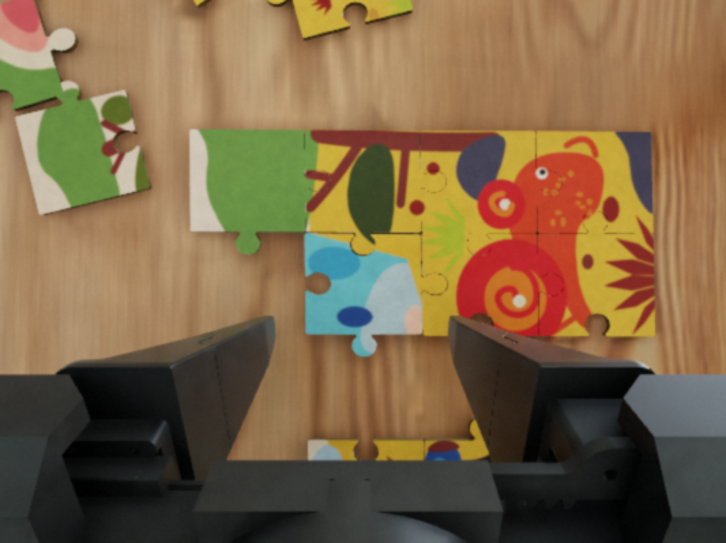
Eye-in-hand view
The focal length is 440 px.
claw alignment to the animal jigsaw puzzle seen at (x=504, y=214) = 0.071 m right, 0.028 m up.
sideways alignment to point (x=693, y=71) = 0.168 m right.
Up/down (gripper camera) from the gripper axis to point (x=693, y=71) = Up.
